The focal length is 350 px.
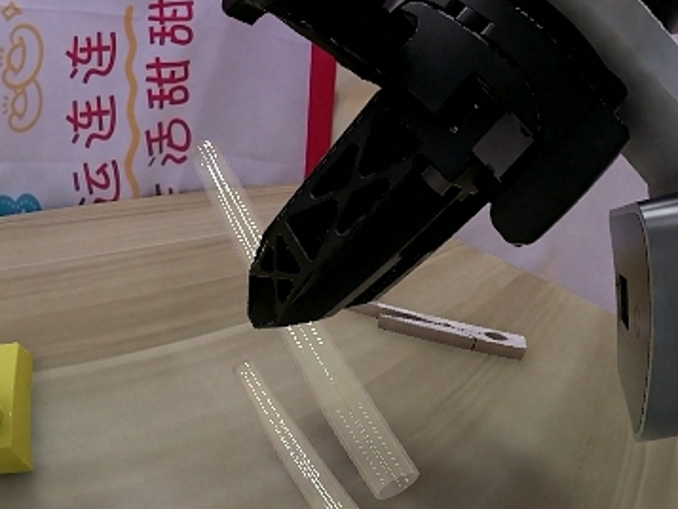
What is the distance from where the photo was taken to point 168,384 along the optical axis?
0.511 feet

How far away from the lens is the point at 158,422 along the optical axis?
0.438ft

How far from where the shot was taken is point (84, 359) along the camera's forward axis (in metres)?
0.151

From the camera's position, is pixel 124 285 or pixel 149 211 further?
pixel 149 211

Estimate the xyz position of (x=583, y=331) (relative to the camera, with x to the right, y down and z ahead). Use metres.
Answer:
(0.214, 0.071, 0.248)

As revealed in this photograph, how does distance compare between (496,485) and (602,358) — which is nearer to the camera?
(496,485)

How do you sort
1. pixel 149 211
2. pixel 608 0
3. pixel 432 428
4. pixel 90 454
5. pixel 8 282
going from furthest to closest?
pixel 149 211 → pixel 8 282 → pixel 432 428 → pixel 90 454 → pixel 608 0

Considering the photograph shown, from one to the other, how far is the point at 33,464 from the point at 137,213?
1.043 feet

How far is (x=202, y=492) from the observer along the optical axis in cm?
10.9

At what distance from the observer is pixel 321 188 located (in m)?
0.074

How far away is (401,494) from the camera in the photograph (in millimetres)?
123

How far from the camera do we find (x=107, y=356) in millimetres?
160

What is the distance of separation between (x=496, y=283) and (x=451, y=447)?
203 mm

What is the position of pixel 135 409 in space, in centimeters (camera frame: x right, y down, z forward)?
(-9.4, 7.8, 13.6)

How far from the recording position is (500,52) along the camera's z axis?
42 millimetres

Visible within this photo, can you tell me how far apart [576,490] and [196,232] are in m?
0.367

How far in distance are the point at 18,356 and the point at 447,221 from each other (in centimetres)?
20.5
